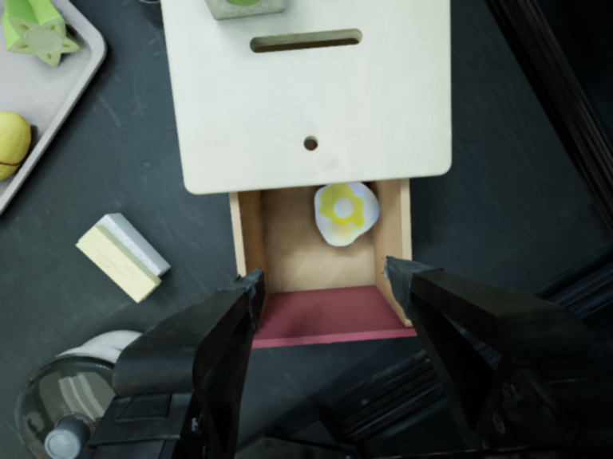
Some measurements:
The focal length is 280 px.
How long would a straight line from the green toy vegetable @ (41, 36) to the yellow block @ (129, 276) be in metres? 0.205 metres
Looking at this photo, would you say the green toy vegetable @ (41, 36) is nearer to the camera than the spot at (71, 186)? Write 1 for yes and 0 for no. 1
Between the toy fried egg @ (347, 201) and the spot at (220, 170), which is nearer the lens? the spot at (220, 170)
